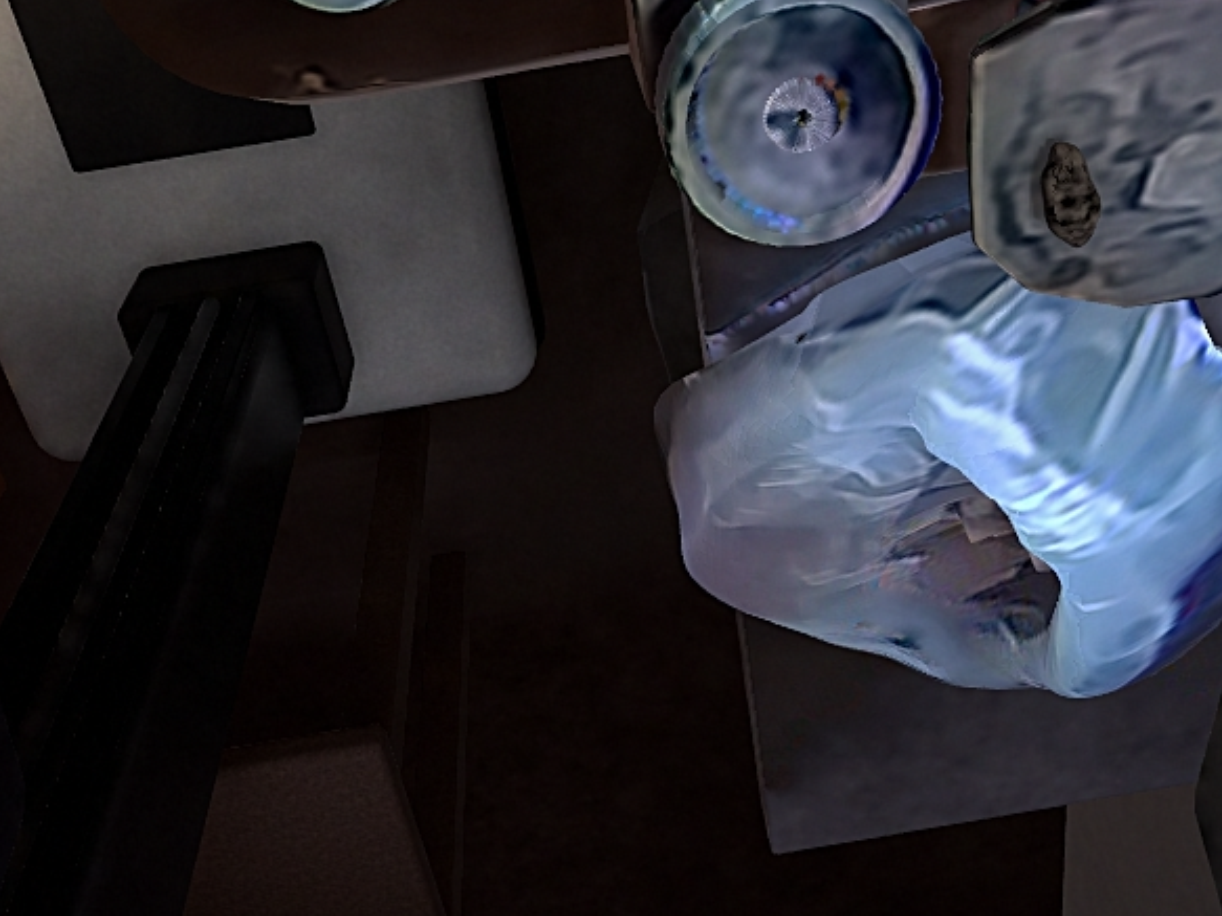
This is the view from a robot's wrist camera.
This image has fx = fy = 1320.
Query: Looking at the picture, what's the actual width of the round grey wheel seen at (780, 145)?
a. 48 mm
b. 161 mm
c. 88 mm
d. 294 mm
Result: a
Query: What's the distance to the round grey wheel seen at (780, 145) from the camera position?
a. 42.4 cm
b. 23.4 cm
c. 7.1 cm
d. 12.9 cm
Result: b
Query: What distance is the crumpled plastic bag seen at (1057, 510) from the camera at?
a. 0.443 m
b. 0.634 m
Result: a
